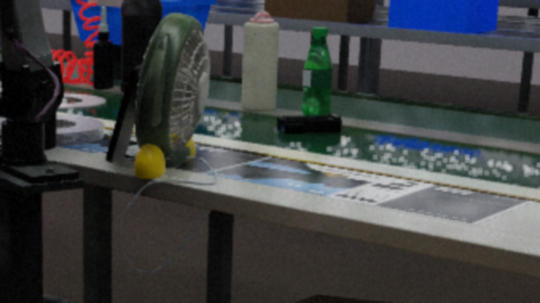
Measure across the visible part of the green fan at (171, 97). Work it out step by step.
Physical size ~ 23.6 cm
Endpoints: (164, 171), (180, 12)
Size in the image = sqrt((180 - 164)**2 + (171 - 12)**2) = 160 px
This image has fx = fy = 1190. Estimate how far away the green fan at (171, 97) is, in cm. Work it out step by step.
Distance = focal length * physical size / size in the image = 1190 * 23.6 / 160 = 175.5 cm
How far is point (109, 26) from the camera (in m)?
2.744
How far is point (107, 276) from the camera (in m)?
2.269
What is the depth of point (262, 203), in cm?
162.7
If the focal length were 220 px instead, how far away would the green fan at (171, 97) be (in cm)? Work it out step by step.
Distance = focal length * physical size / size in the image = 220 * 23.6 / 160 = 32.5 cm
